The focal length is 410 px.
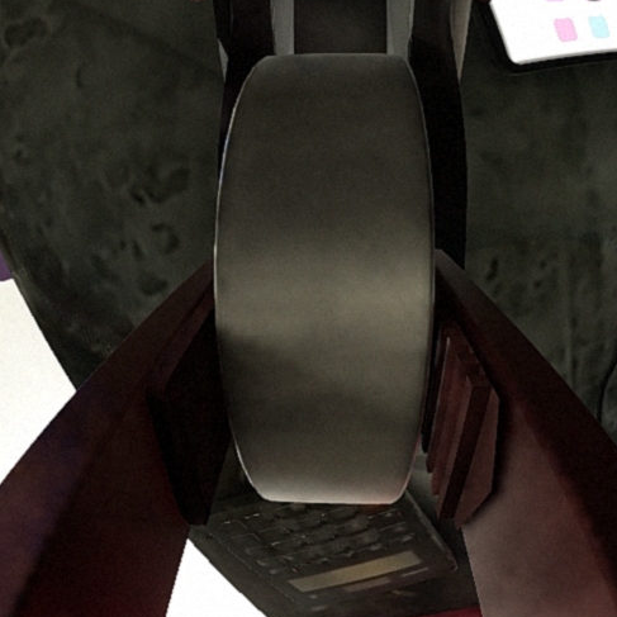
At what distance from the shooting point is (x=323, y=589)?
255 mm

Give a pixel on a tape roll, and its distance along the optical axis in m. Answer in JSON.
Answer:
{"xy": [304, 172], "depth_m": 0.048}

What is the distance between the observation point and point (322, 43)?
11.6cm

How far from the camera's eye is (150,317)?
0.158 ft

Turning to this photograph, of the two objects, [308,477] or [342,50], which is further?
[342,50]

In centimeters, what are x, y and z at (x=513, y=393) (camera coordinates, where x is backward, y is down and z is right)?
(-3.3, 0.7, 1.8)

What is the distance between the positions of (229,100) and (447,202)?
0.179 feet

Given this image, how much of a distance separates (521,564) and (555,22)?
17.2 cm

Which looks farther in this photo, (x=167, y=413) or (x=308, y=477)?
(x=308, y=477)

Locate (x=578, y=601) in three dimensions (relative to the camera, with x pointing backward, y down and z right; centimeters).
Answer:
(-1.7, 1.8, 1.7)

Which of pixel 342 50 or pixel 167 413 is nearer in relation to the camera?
pixel 167 413

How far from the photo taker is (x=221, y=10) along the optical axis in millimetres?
78

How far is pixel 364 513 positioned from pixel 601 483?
0.217 meters

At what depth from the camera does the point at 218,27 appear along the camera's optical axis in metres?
0.078

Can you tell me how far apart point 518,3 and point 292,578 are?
0.347 m

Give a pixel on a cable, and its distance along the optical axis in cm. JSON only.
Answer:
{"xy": [608, 374], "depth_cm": 17.9}

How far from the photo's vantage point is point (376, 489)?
6.1 centimetres

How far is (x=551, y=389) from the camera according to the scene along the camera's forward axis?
0.106ft

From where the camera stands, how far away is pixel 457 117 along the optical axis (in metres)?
0.083
